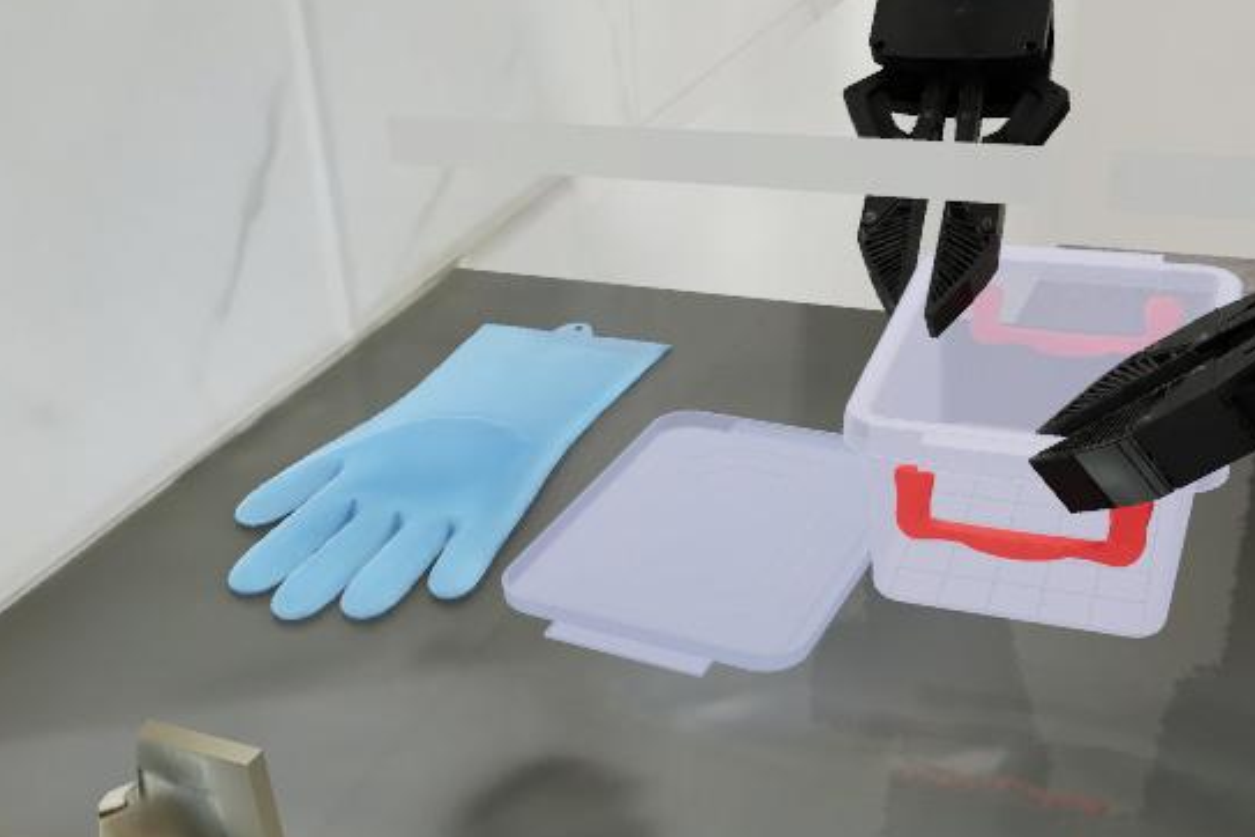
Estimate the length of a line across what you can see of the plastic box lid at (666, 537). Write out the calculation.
True size ~ 15.3 cm
Opposite edges: (557, 519), (863, 571)
Size in the image = sqrt((863 - 557)**2 + (571 - 519)**2) = 310 px
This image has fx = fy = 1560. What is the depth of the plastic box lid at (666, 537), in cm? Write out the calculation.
Distance from the camera = focal length * true size / size in the image = 1560 * 15.3 / 310 = 77.0 cm
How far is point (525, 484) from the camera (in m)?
0.802
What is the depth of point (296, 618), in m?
0.725
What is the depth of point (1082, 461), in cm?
54.7
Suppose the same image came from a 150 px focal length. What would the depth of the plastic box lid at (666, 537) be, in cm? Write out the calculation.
Distance from the camera = focal length * true size / size in the image = 150 * 15.3 / 310 = 7.4 cm
